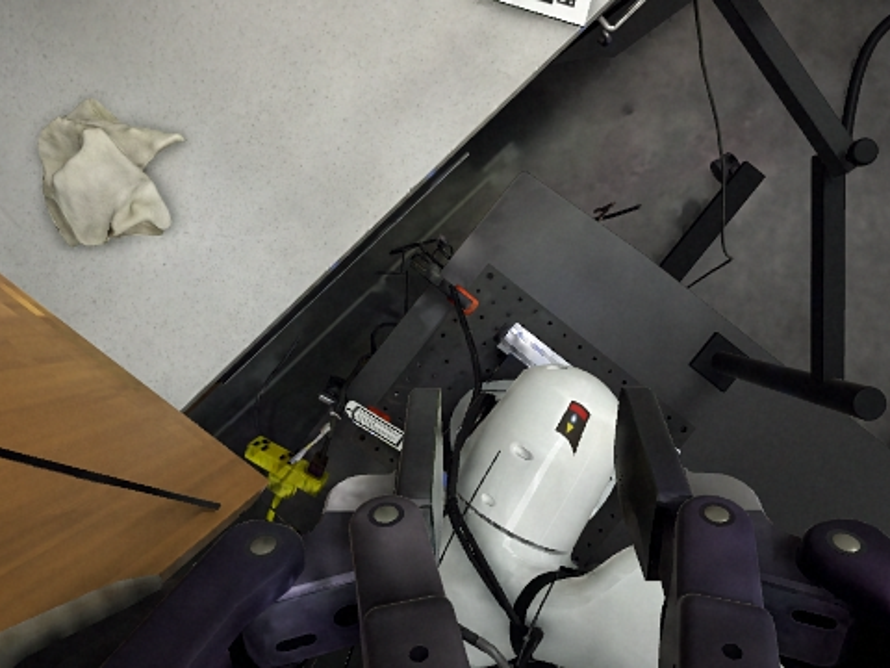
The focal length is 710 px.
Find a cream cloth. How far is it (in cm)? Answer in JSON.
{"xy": [95, 164], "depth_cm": 85.1}
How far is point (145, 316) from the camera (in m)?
0.897
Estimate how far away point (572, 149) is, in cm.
173.0
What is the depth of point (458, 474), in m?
0.572
